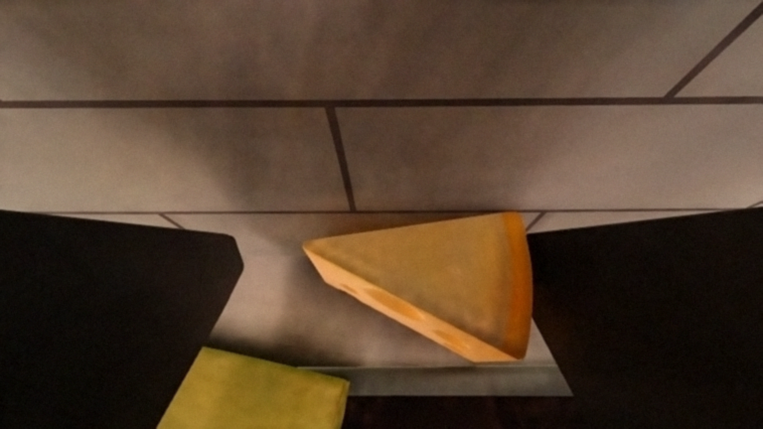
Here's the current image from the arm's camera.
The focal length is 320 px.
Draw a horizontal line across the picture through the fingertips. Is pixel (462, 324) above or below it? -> below
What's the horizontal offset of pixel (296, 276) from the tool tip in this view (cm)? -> left 2.8
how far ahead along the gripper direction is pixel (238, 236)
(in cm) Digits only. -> 1.0
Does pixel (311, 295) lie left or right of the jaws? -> left
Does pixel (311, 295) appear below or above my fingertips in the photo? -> below
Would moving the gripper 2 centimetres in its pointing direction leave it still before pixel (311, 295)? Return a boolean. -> false
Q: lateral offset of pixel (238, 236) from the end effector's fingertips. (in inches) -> left 1.7
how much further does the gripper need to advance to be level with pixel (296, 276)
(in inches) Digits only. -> 0.5
